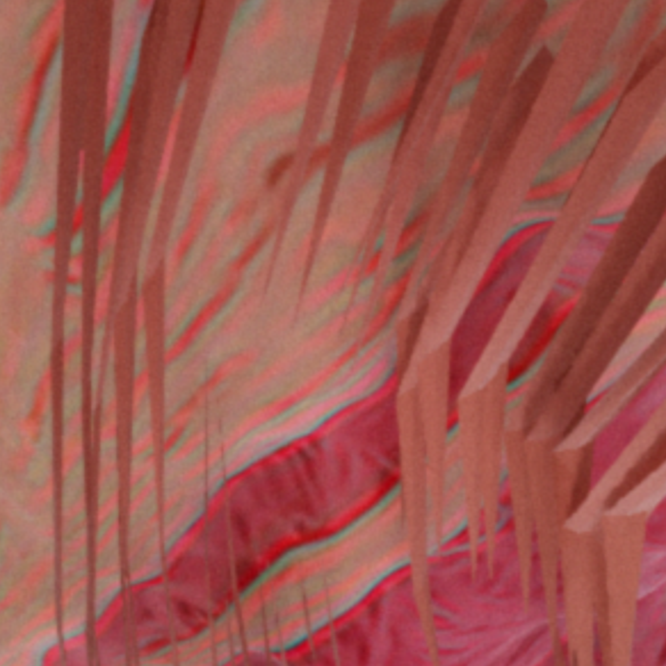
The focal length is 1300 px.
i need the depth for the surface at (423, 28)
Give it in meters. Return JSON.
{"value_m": 0.175}
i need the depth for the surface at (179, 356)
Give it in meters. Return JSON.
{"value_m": 0.245}
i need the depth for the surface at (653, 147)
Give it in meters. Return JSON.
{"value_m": 0.172}
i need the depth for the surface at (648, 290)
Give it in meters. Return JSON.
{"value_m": 0.131}
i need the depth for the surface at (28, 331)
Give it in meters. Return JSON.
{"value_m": 0.261}
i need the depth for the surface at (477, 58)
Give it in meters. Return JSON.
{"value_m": 0.173}
